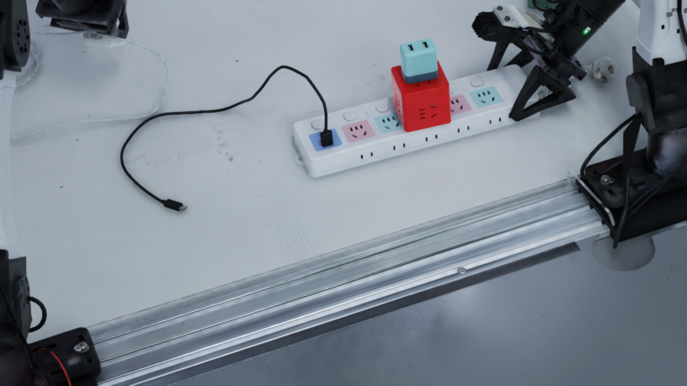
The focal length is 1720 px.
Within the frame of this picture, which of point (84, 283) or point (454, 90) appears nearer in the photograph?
point (84, 283)

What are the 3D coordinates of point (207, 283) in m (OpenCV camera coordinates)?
(-0.156, 0.104, 1.970)

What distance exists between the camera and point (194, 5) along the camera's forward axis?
2.390m

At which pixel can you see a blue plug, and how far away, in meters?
(412,65), 2.047 meters

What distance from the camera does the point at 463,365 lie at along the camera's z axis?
182.5cm

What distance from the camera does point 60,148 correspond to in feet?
7.146

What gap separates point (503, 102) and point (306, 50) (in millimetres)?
309

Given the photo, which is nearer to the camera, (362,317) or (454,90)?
(362,317)

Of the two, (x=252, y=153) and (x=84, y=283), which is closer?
(x=84, y=283)

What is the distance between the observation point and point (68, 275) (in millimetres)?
2001

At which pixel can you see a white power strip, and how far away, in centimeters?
(492, 96), 213.2 centimeters

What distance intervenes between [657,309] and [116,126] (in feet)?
2.451

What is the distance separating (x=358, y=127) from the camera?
6.918 feet

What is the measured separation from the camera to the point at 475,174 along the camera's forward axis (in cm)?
207.2

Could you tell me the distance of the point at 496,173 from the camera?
2071 mm

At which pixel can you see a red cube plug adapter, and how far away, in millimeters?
(422,98), 2062 millimeters

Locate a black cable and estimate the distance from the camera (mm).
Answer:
(221, 109), 2201 mm

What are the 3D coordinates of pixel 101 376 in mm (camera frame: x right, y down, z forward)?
(-261, 199, 1857)

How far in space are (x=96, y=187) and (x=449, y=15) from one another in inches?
21.48

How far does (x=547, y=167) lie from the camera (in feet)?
6.791

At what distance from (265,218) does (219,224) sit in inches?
2.16
